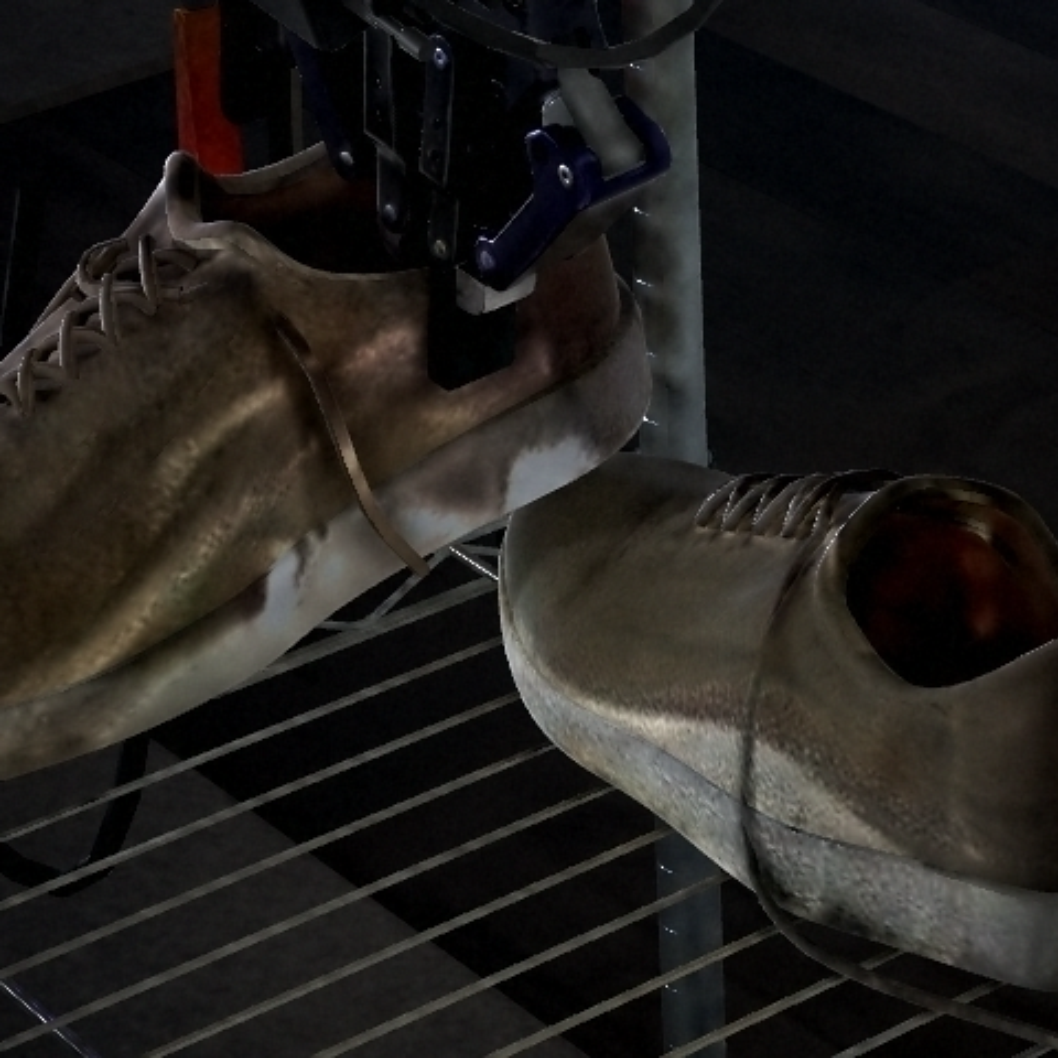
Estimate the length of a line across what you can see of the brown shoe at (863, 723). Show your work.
Physical size ≈ 13.4 cm
Opposite edges: (742, 882), (1029, 507)
Apparent size = √((1029 - 742)² + (882 - 507)²) = 472 px
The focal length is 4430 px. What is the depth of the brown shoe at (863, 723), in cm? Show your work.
Distance = focal length × physical size / apparent size = 4430 × 13.4 / 472 = 125.8 cm
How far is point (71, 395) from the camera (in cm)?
108.2
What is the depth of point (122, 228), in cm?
303.8
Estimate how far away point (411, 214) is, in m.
1.100
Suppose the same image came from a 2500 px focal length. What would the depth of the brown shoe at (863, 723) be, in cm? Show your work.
Distance = focal length × physical size / apparent size = 2500 × 13.4 / 472 = 71.0 cm
